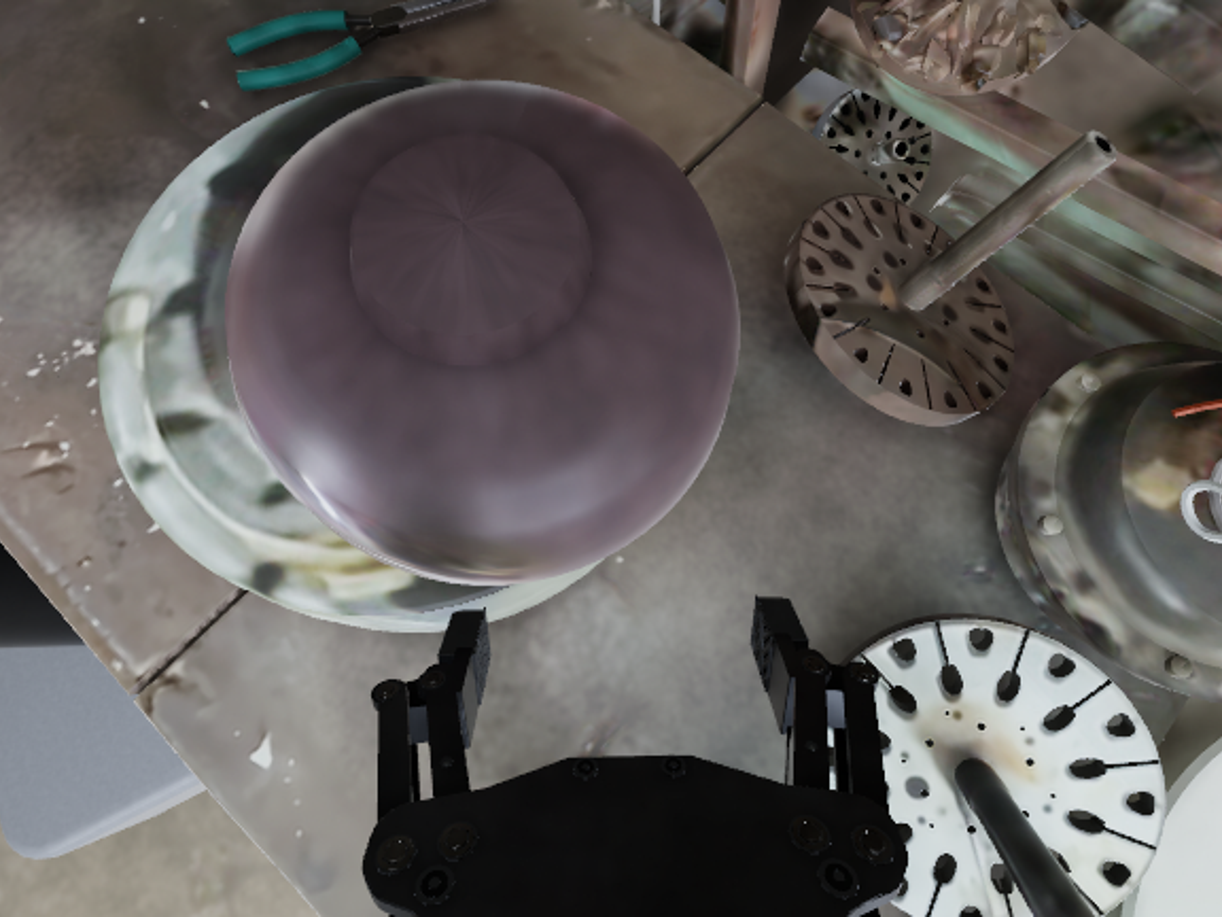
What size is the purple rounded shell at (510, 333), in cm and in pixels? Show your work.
Actual size ≈ 16.2 cm
Opposite edges: (227, 333), (740, 333)
Size in pixels = 740 - 227 = 513 px
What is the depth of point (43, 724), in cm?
83.2
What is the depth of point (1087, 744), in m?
0.27
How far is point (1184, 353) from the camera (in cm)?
31.2
